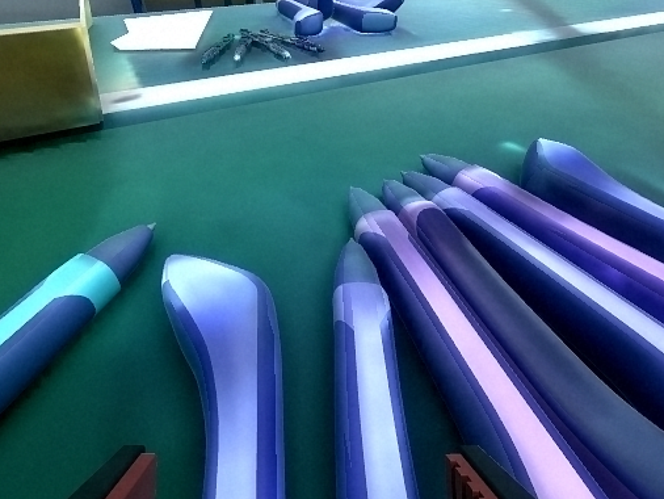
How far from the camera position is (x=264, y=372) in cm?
9.4

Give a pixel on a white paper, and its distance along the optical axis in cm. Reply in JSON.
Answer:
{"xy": [184, 30], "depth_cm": 34.8}

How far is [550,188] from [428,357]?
4.52 inches

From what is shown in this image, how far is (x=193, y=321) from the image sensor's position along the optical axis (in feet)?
0.33

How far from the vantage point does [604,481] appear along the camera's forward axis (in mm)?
90

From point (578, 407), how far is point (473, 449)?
4.1 cm

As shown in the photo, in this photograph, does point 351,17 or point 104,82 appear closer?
point 104,82

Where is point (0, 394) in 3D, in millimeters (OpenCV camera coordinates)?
(-95, 41, 92)

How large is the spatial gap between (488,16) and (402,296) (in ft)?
1.72

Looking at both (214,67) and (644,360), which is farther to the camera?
(214,67)

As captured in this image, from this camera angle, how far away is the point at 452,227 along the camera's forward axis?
5.66 inches

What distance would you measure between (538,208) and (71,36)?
264 millimetres

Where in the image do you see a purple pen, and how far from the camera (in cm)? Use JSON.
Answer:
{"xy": [369, 491], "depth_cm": 8.0}

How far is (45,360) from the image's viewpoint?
0.339 feet

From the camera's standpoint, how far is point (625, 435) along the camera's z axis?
9.2cm

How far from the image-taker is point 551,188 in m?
0.17

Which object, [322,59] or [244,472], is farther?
[322,59]

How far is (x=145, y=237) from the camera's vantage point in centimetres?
13.6

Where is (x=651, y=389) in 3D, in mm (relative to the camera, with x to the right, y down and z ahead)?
(89, 38, 111)
